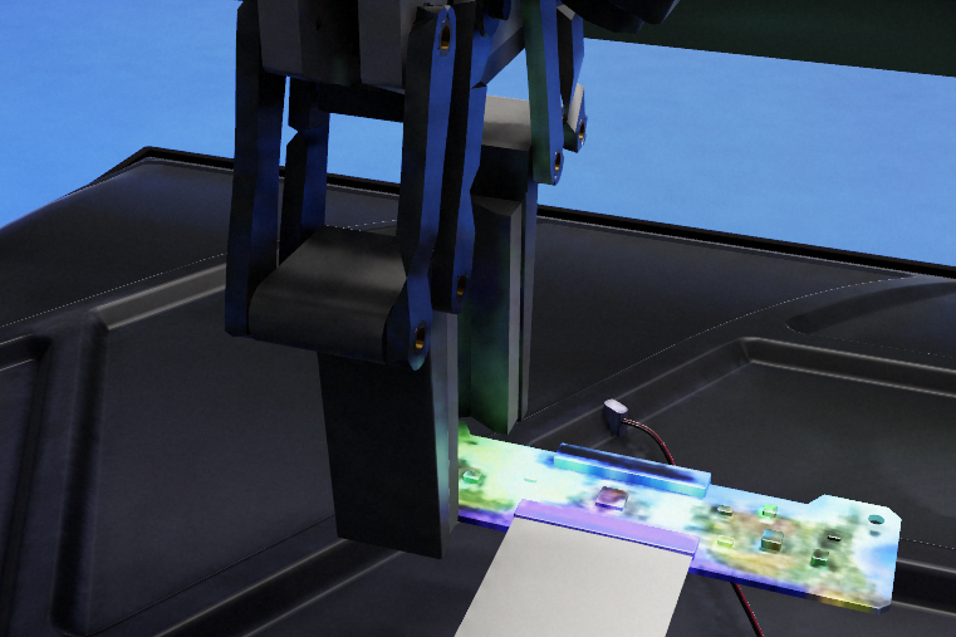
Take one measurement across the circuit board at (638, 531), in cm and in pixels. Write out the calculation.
Actual size ≈ 8.4 cm
Edge pixels: (494, 529), (899, 536)
Size in the image = √((899 - 494)² + (536 - 529)²) = 405 px
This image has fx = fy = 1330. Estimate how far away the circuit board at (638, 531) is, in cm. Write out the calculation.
Distance from the camera = focal length · actual size / size in the image = 1330 · 8.4 / 405 = 27.6 cm
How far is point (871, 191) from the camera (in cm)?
64.0
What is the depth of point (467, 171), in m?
0.23
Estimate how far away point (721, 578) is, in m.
0.26
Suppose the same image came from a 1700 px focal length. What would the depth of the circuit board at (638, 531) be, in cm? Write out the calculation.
Distance from the camera = focal length · actual size / size in the image = 1700 · 8.4 / 405 = 35.3 cm
